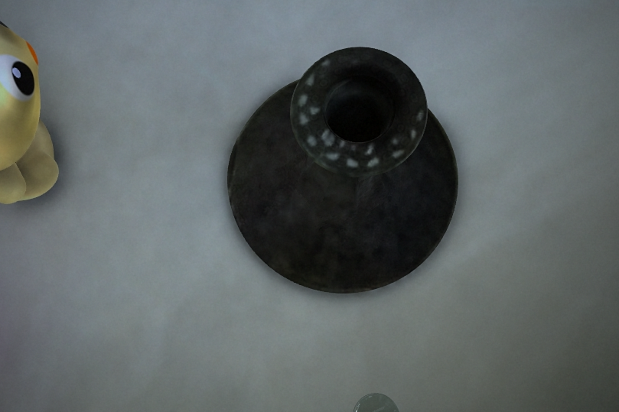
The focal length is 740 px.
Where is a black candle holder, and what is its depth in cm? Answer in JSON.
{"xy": [360, 186], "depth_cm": 27.8}
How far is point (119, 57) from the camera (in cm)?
33.1
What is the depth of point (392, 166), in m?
0.22
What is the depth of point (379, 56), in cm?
22.9
